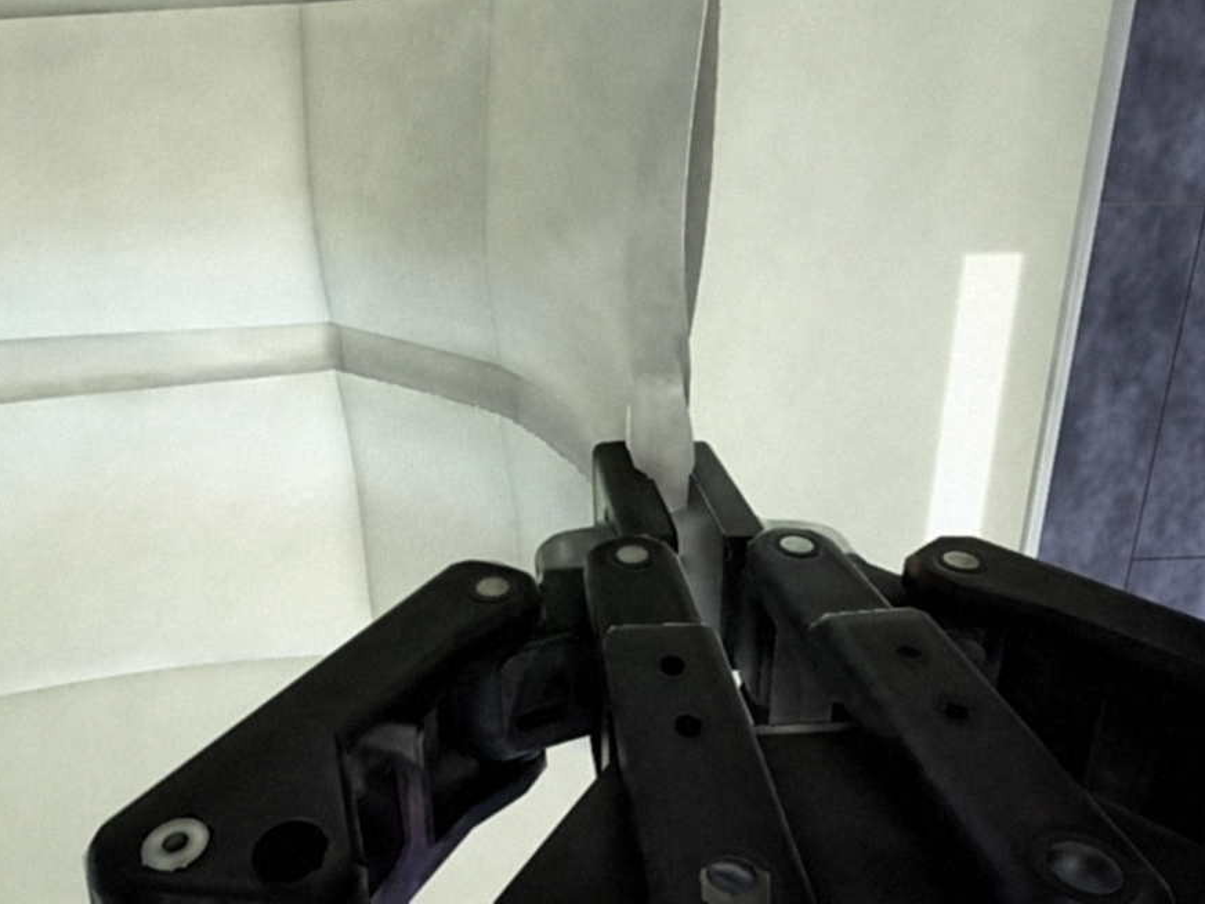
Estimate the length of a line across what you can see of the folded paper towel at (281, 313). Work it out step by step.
True size ≈ 17.1 cm
Edge pixels: (256, 5), (310, 655)
Size in the image = √((310 − 256)² + (655 − 5)²) = 652 px
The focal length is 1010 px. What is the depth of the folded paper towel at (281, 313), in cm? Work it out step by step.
Distance = focal length × true size ÷ size in the image = 1010 × 17.1 ÷ 652 = 26.5 cm
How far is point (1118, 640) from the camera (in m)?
0.11
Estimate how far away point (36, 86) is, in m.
0.23
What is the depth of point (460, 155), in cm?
20.3
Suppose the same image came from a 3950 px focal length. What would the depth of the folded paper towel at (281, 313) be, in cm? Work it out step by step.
Distance = focal length × true size ÷ size in the image = 3950 × 17.1 ÷ 652 = 103.6 cm
